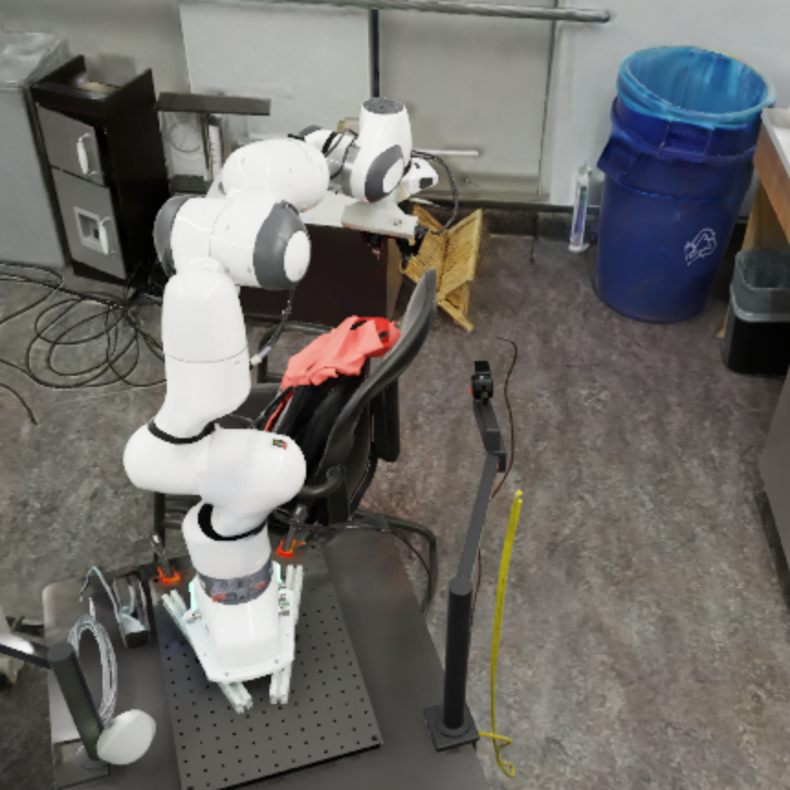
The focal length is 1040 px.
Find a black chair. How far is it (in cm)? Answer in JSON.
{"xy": [354, 455], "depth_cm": 252.0}
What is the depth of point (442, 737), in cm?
165.6
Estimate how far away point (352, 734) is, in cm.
165.2
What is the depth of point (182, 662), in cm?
172.2
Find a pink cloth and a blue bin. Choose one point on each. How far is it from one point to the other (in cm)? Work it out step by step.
Pink cloth: at (351, 356), depth ≈ 215.0 cm
Blue bin: at (682, 112), depth ≈ 331.4 cm
Offset in the image plane ≈ 123.2 cm
Depth offset = 331.4 - 215.0 = 116.4 cm
Total distance = sqrt(offset in the image plane^2 + depth offset^2) = sqrt(123.2^2 + 116.4^2) = 169.5 cm
